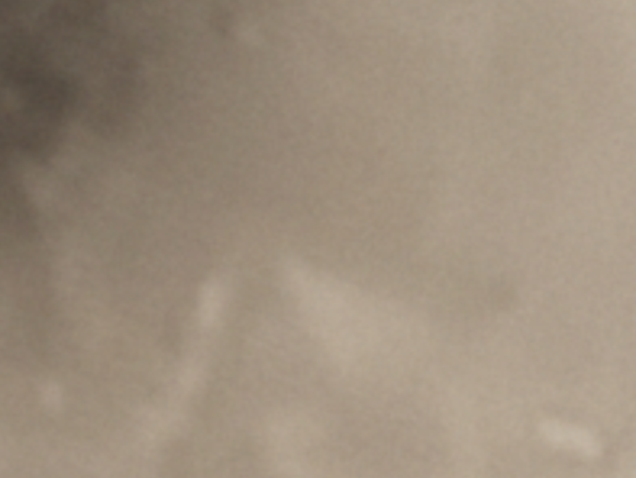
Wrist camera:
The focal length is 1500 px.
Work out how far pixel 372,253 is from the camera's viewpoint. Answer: The camera is 23.8 centimetres from pixel 372,253.
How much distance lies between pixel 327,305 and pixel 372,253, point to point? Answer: roughly 1.1 centimetres
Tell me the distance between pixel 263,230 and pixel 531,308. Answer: ~4.4 centimetres
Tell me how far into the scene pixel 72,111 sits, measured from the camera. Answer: Its depth is about 24.6 centimetres.
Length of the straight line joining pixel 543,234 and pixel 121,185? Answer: ~6.8 centimetres
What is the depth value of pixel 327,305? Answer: Roughly 23.6 centimetres from the viewpoint.
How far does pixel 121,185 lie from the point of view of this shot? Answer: 24.2 centimetres.
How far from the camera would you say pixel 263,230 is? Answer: Roughly 24.0 centimetres.
